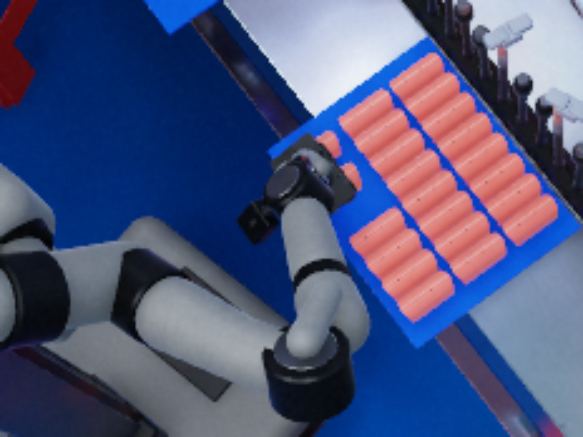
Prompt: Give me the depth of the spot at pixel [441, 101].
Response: 6.7 feet

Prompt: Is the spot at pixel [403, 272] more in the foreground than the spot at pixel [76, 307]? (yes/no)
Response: no

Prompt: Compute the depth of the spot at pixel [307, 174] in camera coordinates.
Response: 5.6 feet

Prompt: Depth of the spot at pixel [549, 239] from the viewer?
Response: 6.5 feet

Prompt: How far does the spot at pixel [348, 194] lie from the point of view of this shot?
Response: 6.2 feet

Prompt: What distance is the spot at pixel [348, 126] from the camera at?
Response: 6.7 feet

